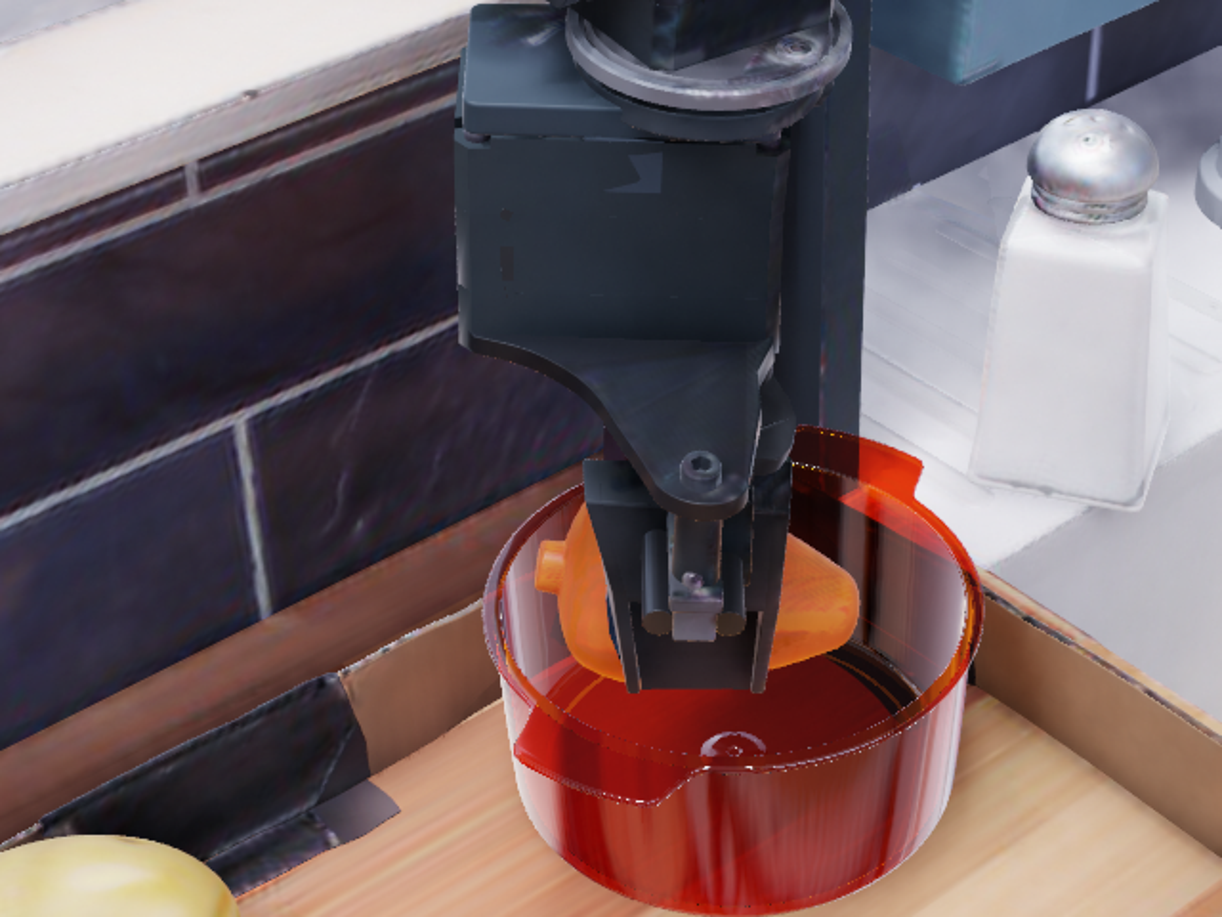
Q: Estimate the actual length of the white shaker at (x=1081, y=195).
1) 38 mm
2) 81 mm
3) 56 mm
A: 2
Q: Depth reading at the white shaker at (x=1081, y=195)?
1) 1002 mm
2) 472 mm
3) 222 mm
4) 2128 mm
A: 2
